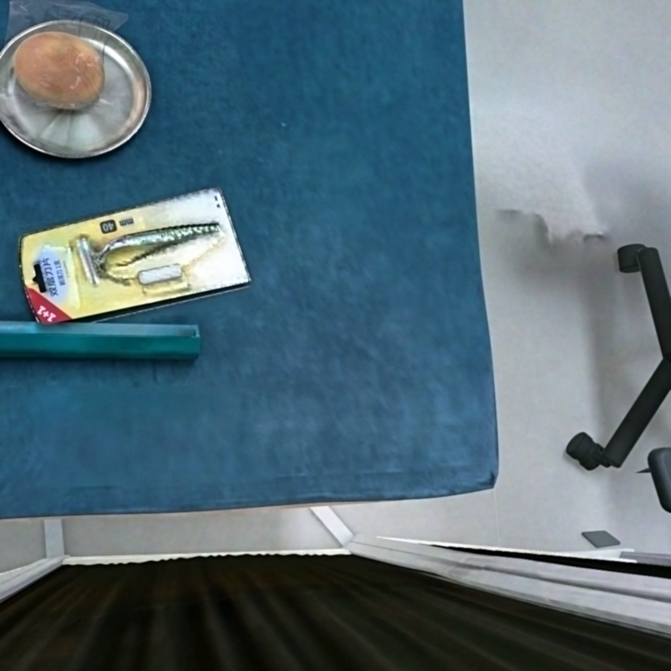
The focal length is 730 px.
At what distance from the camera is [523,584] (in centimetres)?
59.0

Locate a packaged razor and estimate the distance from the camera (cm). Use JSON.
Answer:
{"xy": [97, 249], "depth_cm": 64.0}

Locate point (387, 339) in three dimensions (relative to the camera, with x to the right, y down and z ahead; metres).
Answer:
(0.050, 0.003, 0.690)

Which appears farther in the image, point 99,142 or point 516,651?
point 99,142

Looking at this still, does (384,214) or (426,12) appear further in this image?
(426,12)

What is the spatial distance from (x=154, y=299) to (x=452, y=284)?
0.937 feet

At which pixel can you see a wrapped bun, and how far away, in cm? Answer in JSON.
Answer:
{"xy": [69, 73], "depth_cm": 63.4}

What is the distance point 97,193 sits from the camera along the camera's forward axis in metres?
0.661

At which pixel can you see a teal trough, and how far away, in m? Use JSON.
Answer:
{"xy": [60, 335], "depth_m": 0.571}

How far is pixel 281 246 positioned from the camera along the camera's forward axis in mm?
687

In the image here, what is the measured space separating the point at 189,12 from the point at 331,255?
28.2 centimetres

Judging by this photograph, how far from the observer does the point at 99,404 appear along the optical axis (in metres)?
0.622

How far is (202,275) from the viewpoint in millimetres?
655

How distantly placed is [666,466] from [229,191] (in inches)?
21.62

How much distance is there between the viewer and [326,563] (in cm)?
102.1

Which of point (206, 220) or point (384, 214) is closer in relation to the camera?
point (206, 220)

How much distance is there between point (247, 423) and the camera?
64.5 cm

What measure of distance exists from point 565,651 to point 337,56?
594mm

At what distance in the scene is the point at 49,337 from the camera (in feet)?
1.870

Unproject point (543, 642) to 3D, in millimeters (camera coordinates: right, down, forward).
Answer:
(112, 166, 392)
